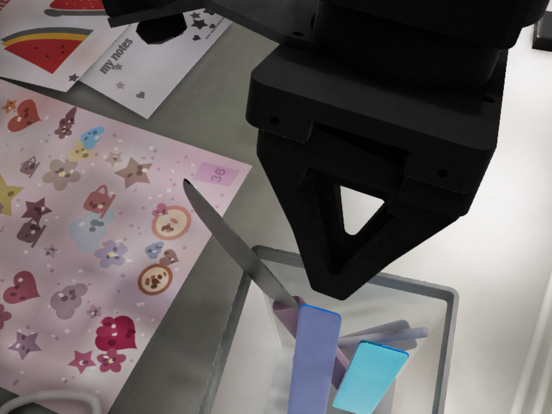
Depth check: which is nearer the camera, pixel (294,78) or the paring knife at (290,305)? pixel (294,78)
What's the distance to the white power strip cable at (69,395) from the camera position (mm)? 353 millimeters
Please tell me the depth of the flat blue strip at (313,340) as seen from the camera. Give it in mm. 274 millimeters
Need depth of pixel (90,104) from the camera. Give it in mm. 479 millimeters
